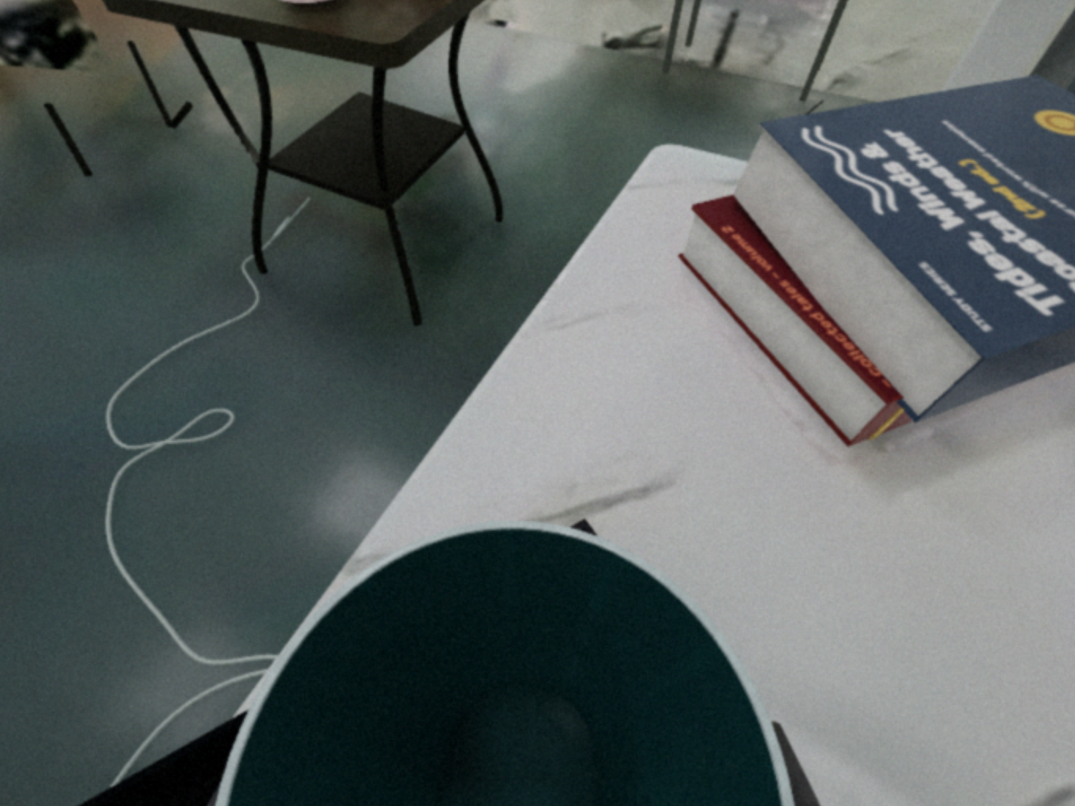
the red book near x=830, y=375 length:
0.189 m
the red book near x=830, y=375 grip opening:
0.043 m
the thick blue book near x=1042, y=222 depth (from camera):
0.255 m
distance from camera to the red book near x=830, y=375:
0.273 m
